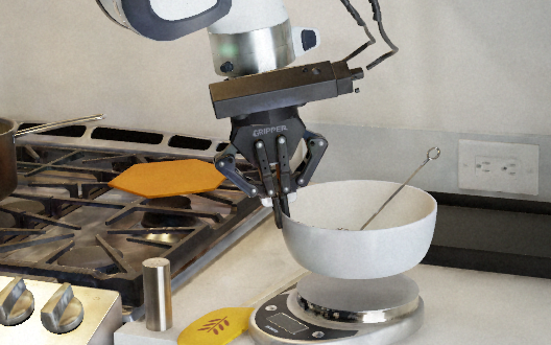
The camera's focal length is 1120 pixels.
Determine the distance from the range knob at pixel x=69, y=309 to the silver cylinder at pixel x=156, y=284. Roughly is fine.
0.1 metres

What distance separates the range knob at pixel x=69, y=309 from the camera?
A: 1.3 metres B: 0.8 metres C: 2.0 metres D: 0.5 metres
A

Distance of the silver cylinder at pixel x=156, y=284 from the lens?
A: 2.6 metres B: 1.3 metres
B

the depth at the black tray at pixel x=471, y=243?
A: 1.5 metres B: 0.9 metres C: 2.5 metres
A

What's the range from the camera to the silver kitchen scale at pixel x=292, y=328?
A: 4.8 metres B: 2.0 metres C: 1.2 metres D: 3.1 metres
C

